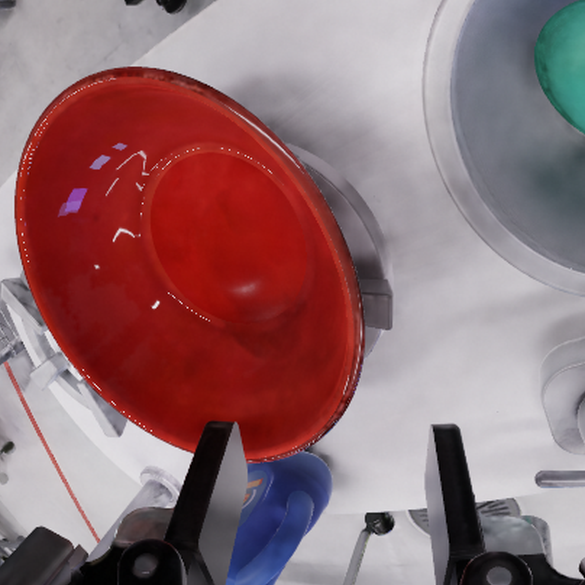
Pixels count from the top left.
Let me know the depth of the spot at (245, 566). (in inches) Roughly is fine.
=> 9in
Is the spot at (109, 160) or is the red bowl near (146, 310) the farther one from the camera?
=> the red bowl near (146, 310)
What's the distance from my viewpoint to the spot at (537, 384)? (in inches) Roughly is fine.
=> 8in
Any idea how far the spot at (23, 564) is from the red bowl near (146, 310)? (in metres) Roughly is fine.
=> 0.18m
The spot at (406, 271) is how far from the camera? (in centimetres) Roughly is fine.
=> 22cm
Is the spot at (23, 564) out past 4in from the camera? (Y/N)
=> N
